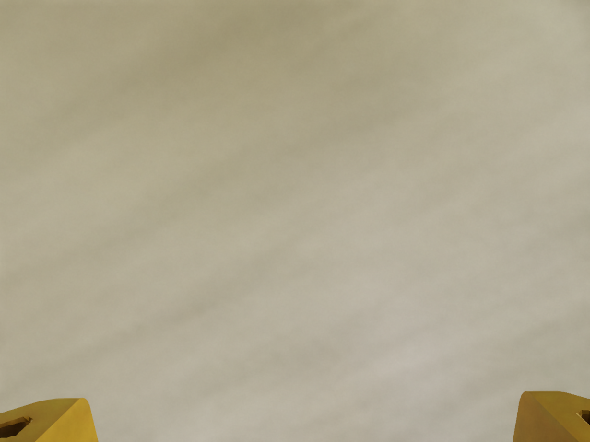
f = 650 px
Judge whether the surface at column 404, row 321 lies more than 10 centimetres away from the camera. -> yes
How far is the surface at column 336, row 384 located from the surface at column 404, row 321? -> About 3.8 centimetres.
Checking: how far is the surface at column 87, row 398 from my camera right now? -> Depth: 23.9 centimetres.
So how far away from us is the surface at column 474, row 15 in this picture? -> Roughly 17.5 centimetres.
